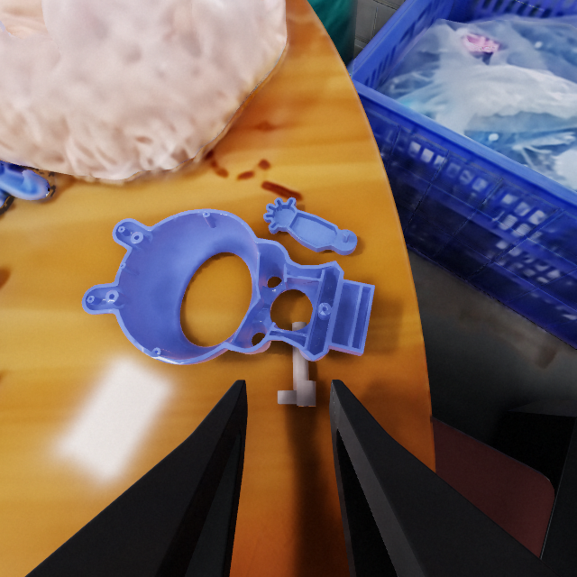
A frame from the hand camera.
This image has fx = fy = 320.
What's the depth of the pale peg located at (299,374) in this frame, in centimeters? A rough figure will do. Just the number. 12
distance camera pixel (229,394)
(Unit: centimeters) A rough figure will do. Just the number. 9
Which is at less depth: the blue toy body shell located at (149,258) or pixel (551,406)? blue toy body shell located at (149,258)
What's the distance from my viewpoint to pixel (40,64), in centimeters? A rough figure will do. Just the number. 13
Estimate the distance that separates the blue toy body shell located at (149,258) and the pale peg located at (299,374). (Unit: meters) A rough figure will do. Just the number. 0.08
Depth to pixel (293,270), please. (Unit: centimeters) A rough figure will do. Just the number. 12
